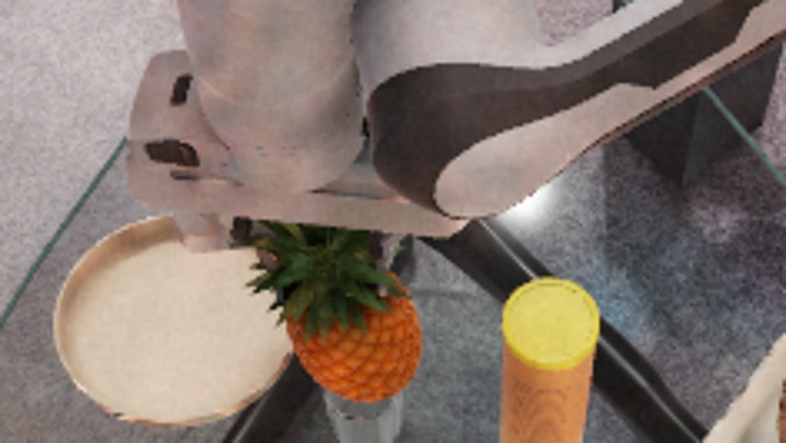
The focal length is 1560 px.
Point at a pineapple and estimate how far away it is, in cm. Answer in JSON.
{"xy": [361, 351], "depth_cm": 105.4}
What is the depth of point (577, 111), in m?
0.747
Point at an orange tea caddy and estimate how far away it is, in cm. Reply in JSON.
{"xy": [564, 331], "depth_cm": 108.6}
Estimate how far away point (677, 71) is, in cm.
75.3
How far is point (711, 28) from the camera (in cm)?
74.1
